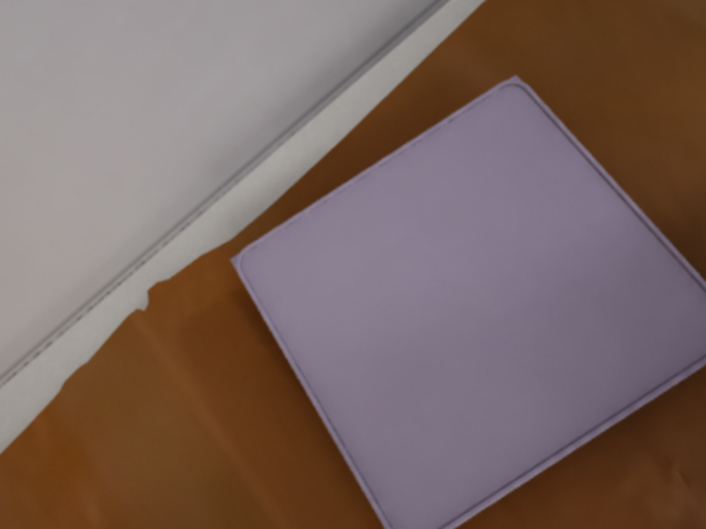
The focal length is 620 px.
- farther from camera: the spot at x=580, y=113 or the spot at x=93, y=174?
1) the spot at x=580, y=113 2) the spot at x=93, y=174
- 1
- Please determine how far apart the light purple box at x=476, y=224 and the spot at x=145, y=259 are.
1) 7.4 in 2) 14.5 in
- 1
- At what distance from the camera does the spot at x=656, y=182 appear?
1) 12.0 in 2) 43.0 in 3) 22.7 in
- 1
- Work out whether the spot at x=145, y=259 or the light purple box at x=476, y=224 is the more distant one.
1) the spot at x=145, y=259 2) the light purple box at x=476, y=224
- 1
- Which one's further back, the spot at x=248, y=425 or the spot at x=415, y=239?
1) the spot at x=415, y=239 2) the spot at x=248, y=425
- 2
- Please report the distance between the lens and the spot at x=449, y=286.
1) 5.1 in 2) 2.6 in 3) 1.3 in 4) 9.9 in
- 4
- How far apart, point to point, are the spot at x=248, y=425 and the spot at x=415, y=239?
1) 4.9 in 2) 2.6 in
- 1
